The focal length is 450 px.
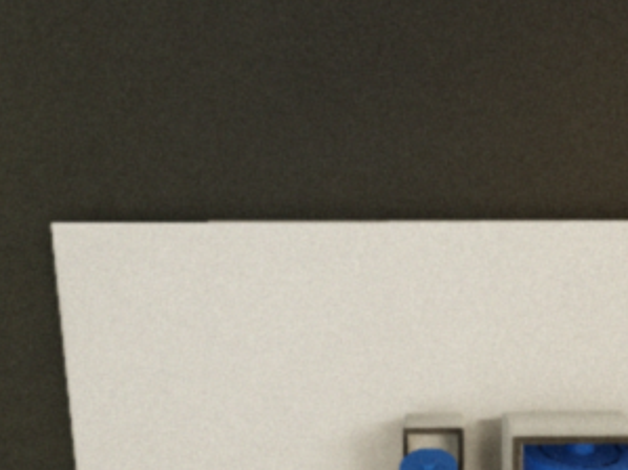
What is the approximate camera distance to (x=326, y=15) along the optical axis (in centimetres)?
15.4

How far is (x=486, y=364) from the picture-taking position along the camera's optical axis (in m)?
0.130

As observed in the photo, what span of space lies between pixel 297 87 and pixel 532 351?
4.46 inches

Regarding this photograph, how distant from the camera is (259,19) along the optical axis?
159mm

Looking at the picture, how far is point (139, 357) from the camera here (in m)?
0.164

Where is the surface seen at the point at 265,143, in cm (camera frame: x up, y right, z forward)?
(2.7, -1.1, 16.1)

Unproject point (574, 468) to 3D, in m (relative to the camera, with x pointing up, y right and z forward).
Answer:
(-0.061, 0.067, 0.095)

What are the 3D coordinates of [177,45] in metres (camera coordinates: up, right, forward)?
(0.056, -0.035, 0.167)

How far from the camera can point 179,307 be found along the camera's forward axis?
160 millimetres

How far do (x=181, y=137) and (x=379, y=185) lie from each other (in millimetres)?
65

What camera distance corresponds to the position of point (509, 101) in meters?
0.138

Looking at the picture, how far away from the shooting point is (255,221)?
0.530ft

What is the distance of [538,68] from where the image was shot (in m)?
0.136

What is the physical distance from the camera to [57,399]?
180 mm
